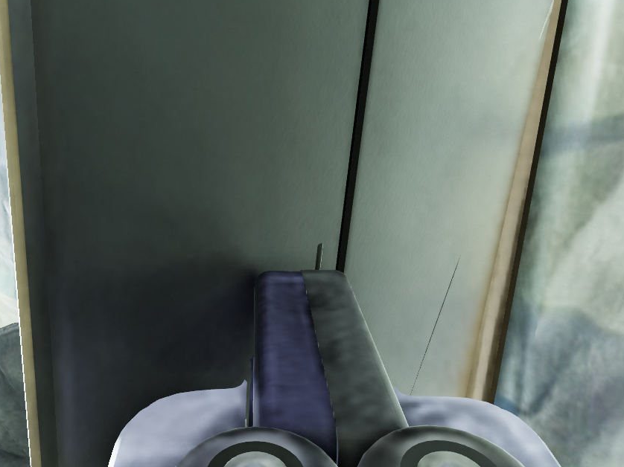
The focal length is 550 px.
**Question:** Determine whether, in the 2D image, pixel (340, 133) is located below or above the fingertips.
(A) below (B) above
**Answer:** (B)

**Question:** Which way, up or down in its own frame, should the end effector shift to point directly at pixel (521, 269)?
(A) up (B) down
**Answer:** (B)

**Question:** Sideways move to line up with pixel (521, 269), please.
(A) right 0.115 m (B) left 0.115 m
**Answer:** (A)

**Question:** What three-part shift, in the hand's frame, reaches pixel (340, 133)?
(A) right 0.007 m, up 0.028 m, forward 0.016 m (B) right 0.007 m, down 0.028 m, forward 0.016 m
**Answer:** (A)

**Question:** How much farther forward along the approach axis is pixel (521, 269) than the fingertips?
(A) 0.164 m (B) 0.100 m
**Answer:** (A)

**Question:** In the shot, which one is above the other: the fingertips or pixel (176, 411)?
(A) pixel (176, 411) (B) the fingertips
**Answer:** (B)

